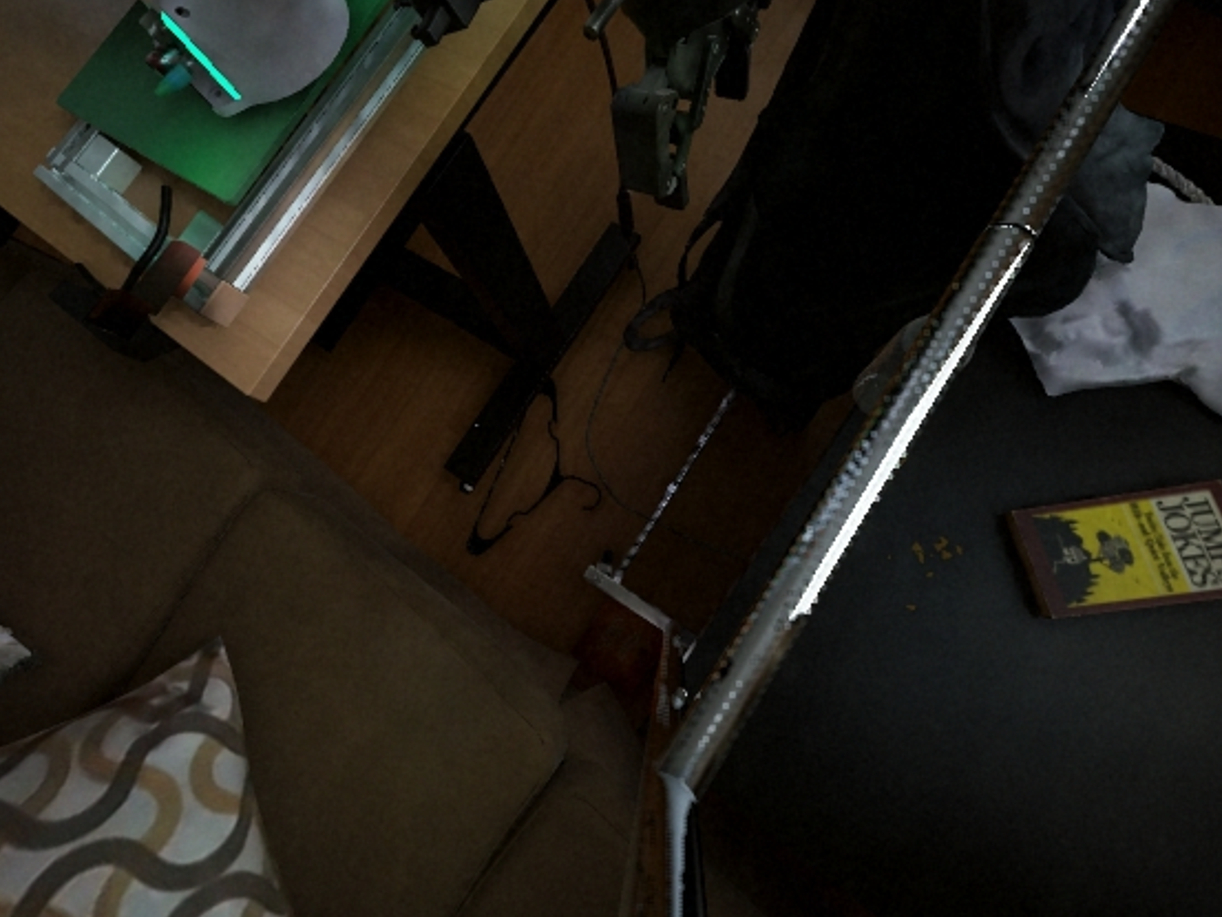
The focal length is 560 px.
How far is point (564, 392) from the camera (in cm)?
122.2
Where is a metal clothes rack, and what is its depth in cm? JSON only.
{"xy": [664, 818], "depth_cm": 19.5}
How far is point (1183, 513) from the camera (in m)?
0.543
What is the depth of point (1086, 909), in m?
0.504
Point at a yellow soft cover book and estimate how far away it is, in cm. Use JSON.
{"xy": [1152, 535], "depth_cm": 54.4}
